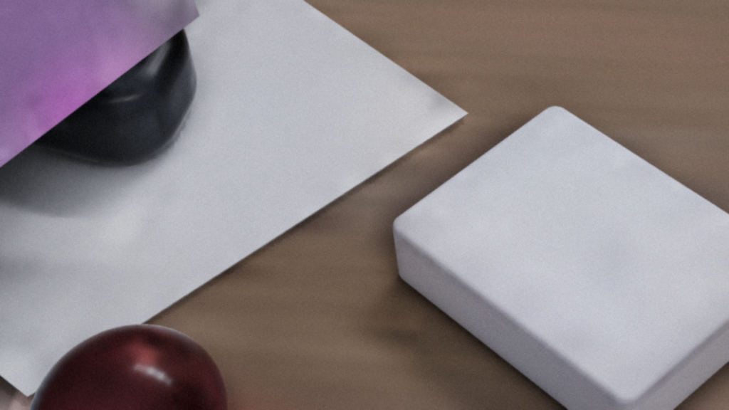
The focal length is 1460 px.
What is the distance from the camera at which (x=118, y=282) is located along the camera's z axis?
46.6cm

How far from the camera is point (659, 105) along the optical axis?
0.496 m

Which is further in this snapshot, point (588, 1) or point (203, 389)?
point (588, 1)

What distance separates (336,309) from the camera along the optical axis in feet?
1.487

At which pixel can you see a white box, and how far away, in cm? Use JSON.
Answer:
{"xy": [651, 263], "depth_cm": 42.0}

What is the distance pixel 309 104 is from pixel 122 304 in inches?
3.95

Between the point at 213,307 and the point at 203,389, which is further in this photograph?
the point at 213,307

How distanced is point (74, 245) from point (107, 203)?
0.78 inches

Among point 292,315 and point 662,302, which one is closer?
point 662,302

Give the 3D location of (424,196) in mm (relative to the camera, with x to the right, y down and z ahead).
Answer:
(20, -3, 480)

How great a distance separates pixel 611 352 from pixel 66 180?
0.658 ft

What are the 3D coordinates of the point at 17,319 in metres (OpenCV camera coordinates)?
(-0.109, 0.036, 0.460)

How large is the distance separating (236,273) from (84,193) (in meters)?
0.065

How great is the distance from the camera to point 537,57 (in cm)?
51.8

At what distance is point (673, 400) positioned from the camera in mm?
411

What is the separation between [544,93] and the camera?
50.6 centimetres

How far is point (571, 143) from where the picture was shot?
0.453 metres

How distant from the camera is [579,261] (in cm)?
42.3
